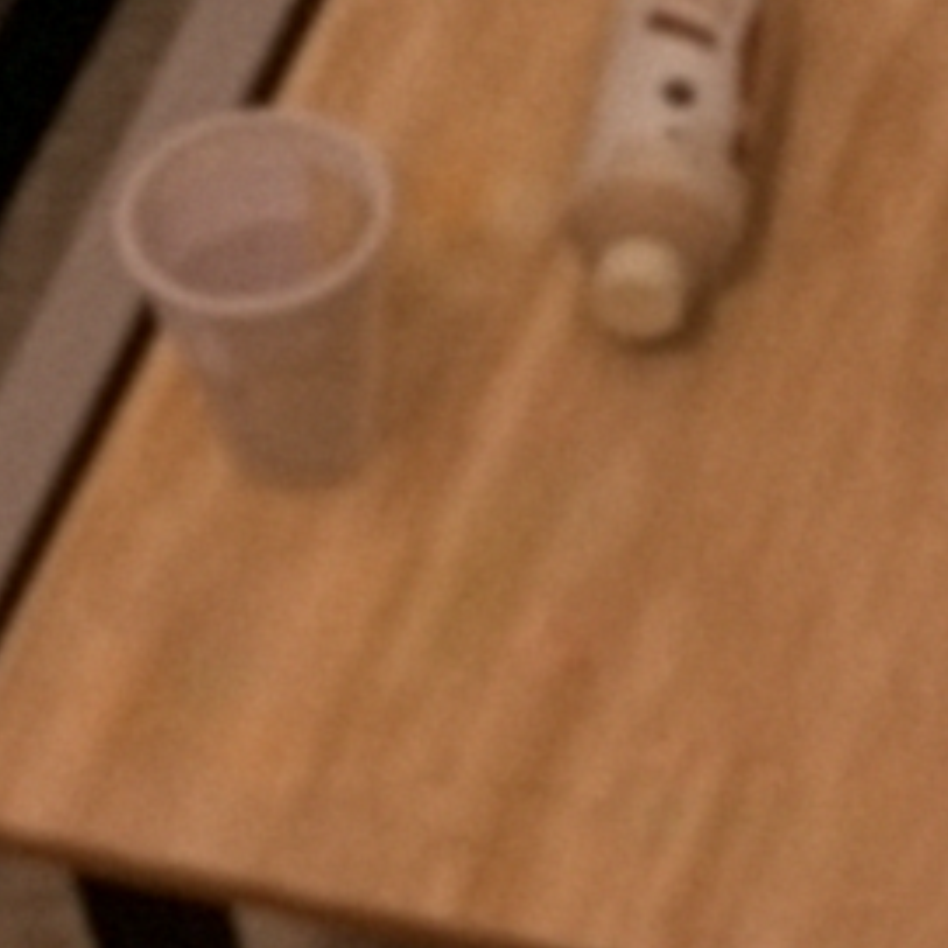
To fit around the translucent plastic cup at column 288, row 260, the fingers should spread nine centimetres.
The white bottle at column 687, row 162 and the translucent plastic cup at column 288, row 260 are sixteen centimetres apart.
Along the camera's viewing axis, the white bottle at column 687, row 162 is one hundred seventy-three centimetres out.
